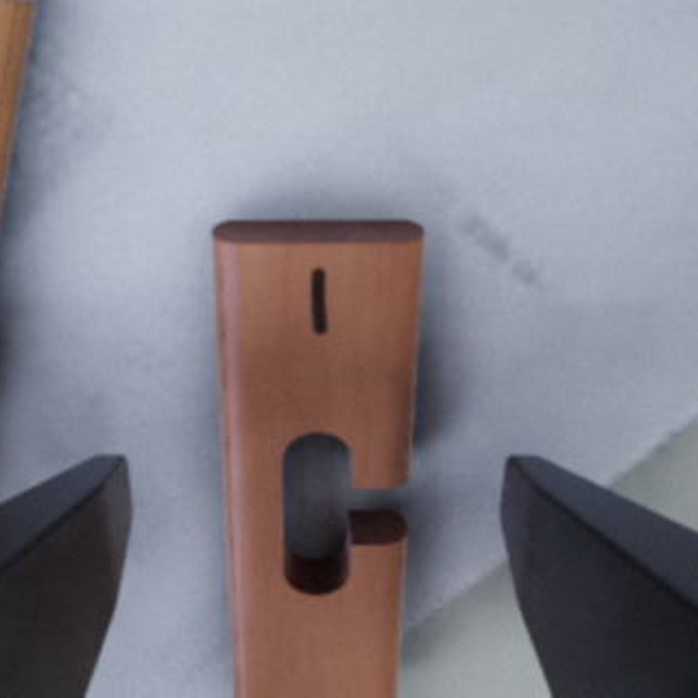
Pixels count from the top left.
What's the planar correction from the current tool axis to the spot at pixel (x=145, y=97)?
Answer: left: 1 inch, up: 2 inches
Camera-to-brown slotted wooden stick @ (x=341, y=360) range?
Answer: approx. 5 inches
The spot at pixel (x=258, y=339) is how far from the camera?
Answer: approx. 5 inches
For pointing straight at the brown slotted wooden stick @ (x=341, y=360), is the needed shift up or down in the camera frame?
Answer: up
